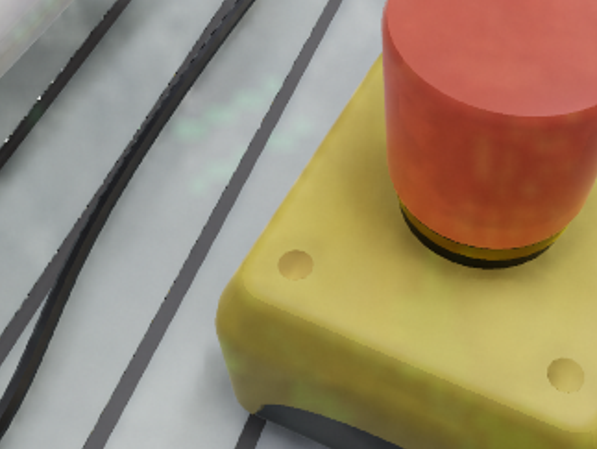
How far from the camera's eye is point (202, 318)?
20.6 cm

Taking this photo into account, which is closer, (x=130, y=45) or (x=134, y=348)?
(x=134, y=348)

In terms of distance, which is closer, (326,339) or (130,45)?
(326,339)

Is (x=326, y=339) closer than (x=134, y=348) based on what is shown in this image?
Yes

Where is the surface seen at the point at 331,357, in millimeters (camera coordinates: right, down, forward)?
(6, 22, 145)

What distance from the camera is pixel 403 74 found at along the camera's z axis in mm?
112

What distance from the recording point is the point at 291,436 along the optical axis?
0.623 feet

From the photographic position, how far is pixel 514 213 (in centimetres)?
12.4

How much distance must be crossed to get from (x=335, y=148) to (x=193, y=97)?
9.2cm

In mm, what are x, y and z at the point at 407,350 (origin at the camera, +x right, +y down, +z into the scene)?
(18, 20, 138)

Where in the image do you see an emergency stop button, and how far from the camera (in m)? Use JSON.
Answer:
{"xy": [370, 305], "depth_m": 0.143}

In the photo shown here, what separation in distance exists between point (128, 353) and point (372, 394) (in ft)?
0.250

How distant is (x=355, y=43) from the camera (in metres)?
0.253

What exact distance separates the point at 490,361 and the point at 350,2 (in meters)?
0.157

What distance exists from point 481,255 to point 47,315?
0.106 meters

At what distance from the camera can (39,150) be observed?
0.771 feet

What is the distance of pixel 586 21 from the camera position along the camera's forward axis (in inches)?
4.39

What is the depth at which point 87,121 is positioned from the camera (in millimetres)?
240
